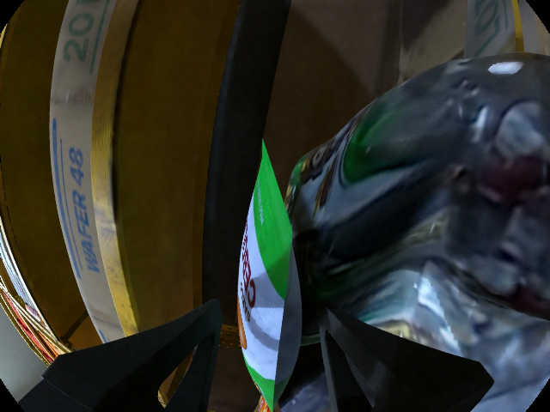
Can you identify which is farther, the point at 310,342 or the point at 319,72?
the point at 319,72

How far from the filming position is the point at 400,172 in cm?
8.2

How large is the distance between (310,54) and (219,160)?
28.2 cm

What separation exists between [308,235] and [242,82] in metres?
0.388

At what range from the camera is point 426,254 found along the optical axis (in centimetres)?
9.7

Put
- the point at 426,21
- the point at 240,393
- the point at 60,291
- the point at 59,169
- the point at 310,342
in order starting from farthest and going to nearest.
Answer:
the point at 240,393, the point at 60,291, the point at 426,21, the point at 59,169, the point at 310,342

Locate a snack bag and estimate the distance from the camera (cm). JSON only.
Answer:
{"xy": [268, 348], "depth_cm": 8.3}

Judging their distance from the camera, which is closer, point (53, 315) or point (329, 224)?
point (329, 224)

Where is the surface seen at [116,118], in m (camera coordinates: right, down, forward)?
(-0.114, -0.063, 0.124)

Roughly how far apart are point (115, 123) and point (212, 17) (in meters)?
0.291

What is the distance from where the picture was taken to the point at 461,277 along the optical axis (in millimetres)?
72

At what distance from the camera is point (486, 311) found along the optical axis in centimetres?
6.0

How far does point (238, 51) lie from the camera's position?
370 mm

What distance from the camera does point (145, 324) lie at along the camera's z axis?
0.272 metres

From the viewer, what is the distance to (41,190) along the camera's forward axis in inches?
12.09

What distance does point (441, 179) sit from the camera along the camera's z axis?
0.281 ft

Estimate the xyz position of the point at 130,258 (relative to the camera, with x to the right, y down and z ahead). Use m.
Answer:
(-0.176, 0.064, 0.228)

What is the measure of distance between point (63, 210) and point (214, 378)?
106.6 cm
